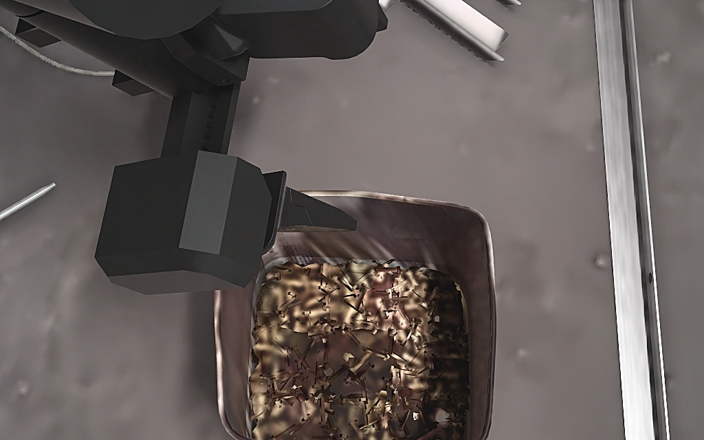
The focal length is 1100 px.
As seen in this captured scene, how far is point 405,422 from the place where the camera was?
1.793ft

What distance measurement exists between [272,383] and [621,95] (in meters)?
0.281

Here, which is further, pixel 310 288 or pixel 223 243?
pixel 310 288

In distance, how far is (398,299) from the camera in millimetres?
565

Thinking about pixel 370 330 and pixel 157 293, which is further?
pixel 370 330

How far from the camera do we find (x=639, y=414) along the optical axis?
0.603 m

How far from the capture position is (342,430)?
54.2cm

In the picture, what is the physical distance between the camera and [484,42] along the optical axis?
67.4cm

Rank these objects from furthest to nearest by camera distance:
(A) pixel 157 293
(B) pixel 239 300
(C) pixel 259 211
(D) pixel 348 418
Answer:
(D) pixel 348 418
(B) pixel 239 300
(A) pixel 157 293
(C) pixel 259 211

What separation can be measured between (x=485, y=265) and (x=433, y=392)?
97mm

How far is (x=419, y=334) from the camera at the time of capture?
55.9cm

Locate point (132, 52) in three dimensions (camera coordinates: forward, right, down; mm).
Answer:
(357, -71, -54)

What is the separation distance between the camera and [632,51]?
2.160 feet

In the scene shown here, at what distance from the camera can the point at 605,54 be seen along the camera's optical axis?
2.204 feet

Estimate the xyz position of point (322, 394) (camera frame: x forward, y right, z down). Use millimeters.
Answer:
(547, -15, 87)

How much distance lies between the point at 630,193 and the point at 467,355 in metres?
0.159

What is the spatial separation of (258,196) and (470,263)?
199 mm
